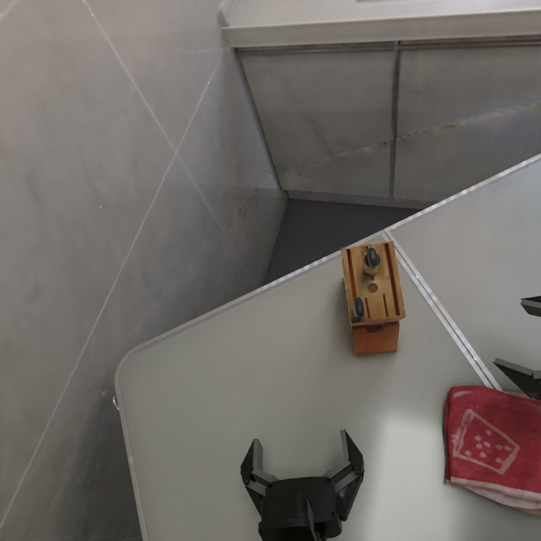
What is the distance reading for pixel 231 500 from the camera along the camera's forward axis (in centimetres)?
65.0

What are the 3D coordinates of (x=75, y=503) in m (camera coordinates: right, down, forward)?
(-0.377, 0.451, 0.793)

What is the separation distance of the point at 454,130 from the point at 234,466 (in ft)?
3.514

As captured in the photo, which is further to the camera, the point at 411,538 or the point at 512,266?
the point at 512,266

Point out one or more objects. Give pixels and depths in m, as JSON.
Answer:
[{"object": "knife", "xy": [371, 256], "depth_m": 0.471}]

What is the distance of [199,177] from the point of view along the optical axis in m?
1.071

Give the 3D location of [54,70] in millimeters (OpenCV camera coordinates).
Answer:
(-329, -305, 625)

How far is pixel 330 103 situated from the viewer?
1226 millimetres

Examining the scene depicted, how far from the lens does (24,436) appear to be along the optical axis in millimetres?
662

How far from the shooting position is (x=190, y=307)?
1114 millimetres

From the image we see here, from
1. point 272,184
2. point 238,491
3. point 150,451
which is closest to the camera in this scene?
point 238,491

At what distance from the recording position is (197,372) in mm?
766

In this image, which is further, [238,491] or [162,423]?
[162,423]

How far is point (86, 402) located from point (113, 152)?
47.6cm

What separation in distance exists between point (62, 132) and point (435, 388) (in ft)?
2.379

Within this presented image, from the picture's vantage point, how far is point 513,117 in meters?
1.103

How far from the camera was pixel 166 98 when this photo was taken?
0.892 metres

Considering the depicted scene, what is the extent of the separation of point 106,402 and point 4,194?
46.3cm
